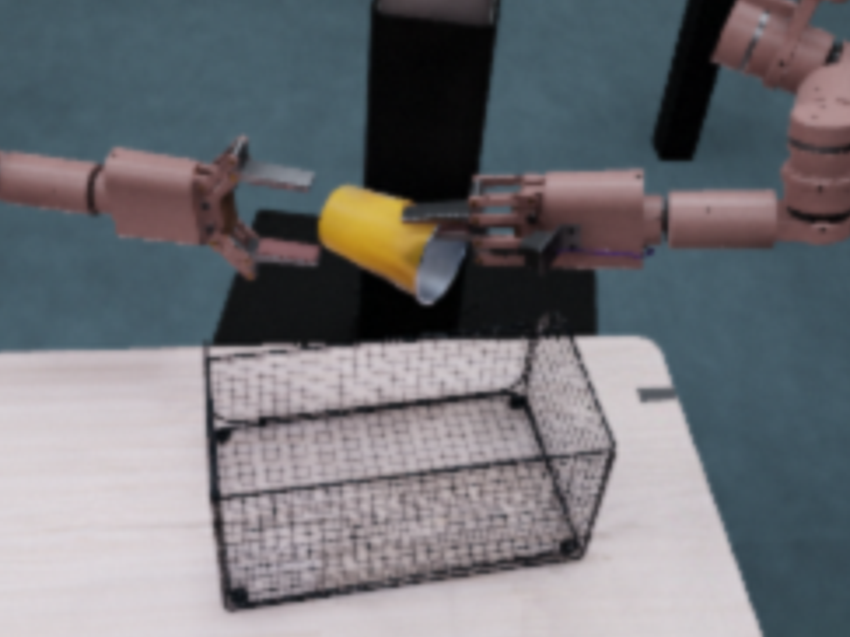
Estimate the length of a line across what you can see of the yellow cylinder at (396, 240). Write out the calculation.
Actual size ≈ 13.0 cm
Opposite edges: (329, 202), (454, 273)
Size in pixels = √((454 − 329)² + (273 − 202)²) = 144 px
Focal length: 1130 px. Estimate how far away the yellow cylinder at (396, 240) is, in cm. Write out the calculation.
Depth = focal length × actual size / size in pixels = 1130 × 13.0 / 144 = 102.0 cm
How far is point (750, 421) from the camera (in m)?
2.068
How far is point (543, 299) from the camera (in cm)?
177.9
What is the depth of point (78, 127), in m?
2.515
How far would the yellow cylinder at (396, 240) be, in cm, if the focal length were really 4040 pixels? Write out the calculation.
Depth = focal length × actual size / size in pixels = 4040 × 13.0 / 144 = 364.7 cm
